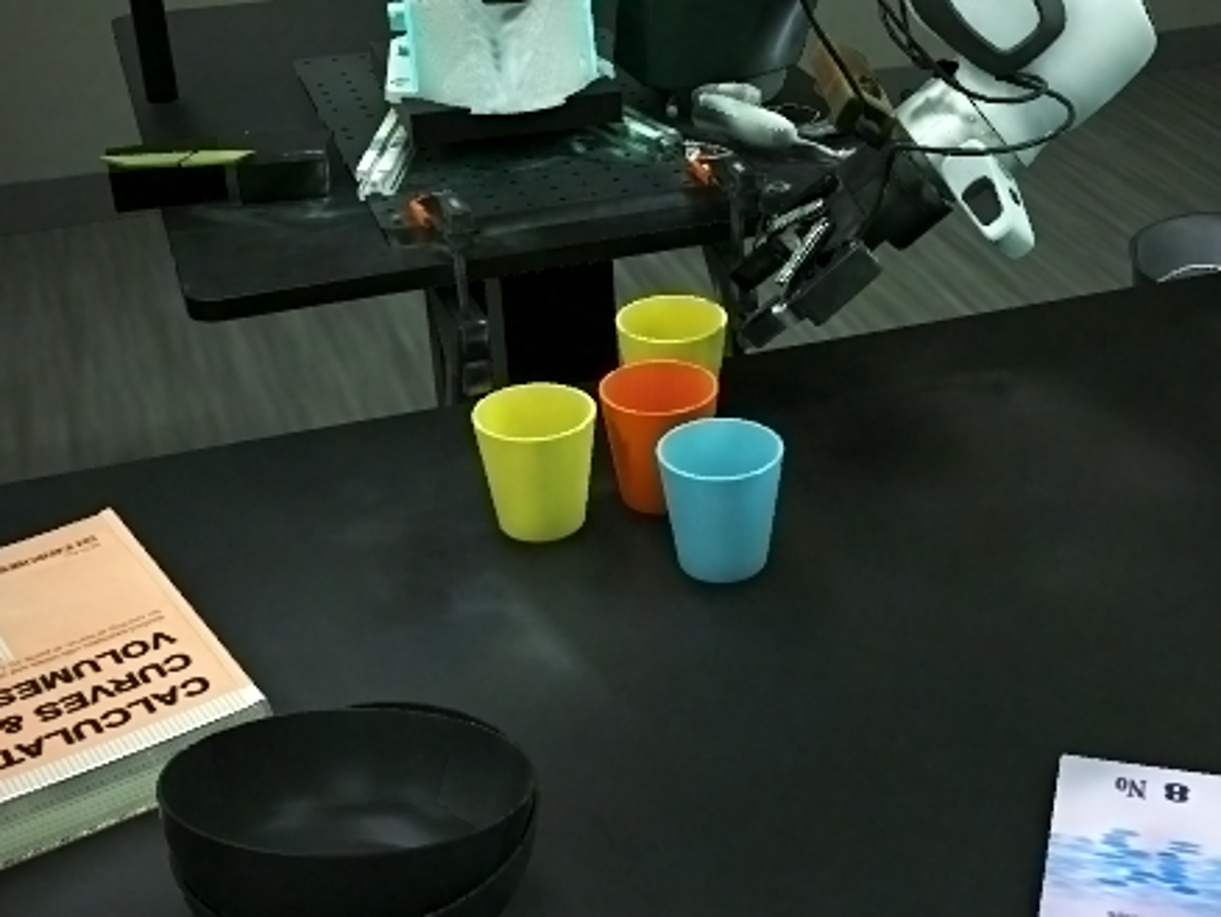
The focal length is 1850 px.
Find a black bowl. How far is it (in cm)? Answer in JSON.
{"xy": [341, 790], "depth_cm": 93.2}
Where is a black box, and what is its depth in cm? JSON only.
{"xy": [157, 174], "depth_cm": 142.1}
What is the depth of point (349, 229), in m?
1.40
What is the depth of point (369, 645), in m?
1.09
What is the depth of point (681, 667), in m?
1.08
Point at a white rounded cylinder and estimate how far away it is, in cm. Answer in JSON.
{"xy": [734, 121], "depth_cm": 154.7}
